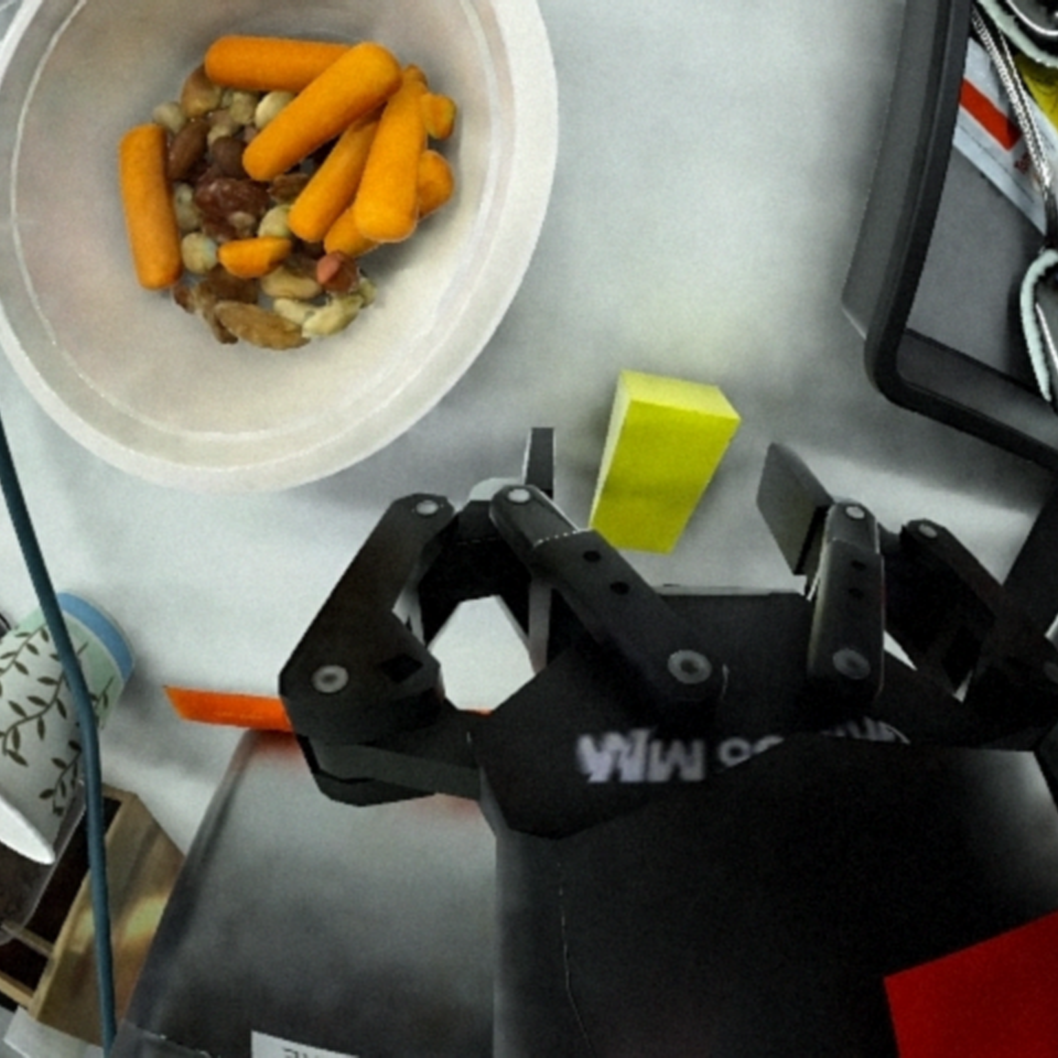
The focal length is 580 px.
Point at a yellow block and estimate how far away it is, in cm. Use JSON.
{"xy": [651, 417], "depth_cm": 14.5}
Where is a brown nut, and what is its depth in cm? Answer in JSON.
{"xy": [241, 316], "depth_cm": 13.9}
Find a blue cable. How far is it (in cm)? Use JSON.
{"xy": [84, 710], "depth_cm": 18.6}
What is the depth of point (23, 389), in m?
0.171
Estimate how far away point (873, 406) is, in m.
0.162
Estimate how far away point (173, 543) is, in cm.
20.7
